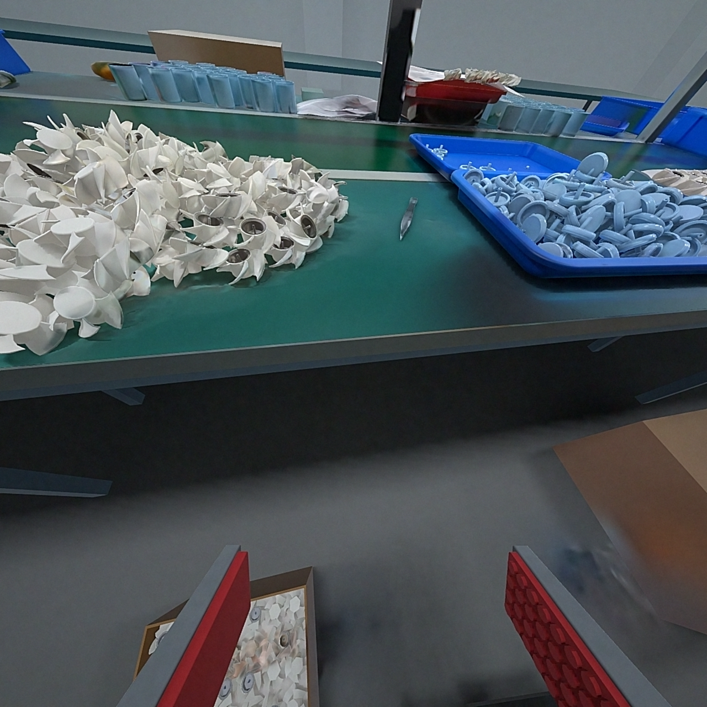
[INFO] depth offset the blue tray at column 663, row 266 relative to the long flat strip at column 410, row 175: -18.0 cm
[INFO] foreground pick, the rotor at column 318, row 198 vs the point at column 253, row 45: The rotor at column 318, row 198
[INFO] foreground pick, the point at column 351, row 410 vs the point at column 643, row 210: The point at column 643, row 210
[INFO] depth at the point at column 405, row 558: 66.7 cm
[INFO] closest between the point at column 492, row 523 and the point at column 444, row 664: The point at column 444, row 664
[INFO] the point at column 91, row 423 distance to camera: 81.1 cm
